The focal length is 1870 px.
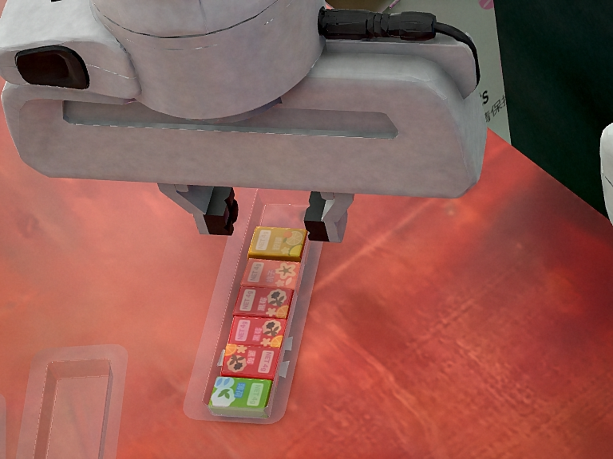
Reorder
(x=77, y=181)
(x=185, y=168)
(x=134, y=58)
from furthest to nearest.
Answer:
(x=77, y=181) > (x=185, y=168) > (x=134, y=58)

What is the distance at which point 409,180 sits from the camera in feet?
2.525

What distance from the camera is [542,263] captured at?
0.833 metres

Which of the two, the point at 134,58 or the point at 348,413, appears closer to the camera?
the point at 134,58

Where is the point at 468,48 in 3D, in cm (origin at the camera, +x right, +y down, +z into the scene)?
(6.2, -7.0, 72.2)

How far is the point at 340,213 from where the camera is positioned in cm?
81.1

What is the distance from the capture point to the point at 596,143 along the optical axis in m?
1.095

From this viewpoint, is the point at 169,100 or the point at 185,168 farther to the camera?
the point at 185,168

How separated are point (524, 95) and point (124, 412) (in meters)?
0.438

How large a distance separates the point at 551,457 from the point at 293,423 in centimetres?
11.1

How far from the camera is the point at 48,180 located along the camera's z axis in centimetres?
91.5

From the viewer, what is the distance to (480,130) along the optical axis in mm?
769

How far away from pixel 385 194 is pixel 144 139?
0.103 meters

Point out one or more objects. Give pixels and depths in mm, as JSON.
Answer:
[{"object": "red packet", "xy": [239, 361], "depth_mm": 816}, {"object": "pink packet", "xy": [262, 277], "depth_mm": 843}]

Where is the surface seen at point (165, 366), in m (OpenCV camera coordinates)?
(-0.063, 0.061, 0.831)

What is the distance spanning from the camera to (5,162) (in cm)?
92.7

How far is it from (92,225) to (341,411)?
168 mm

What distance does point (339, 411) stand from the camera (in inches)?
31.53
